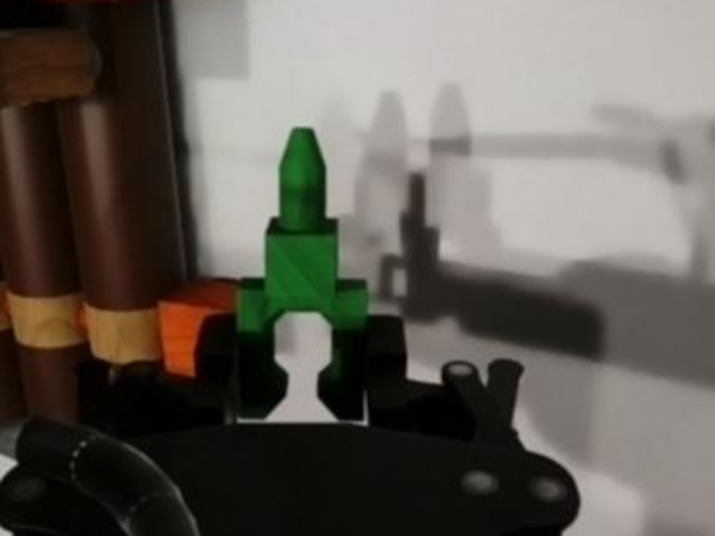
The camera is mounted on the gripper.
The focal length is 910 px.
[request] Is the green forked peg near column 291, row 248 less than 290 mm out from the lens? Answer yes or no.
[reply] yes
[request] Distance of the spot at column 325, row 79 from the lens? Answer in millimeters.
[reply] approximately 235 mm
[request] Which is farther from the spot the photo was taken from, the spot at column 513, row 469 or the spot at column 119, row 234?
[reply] the spot at column 119, row 234
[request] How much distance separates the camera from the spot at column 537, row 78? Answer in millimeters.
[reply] approximately 213 mm
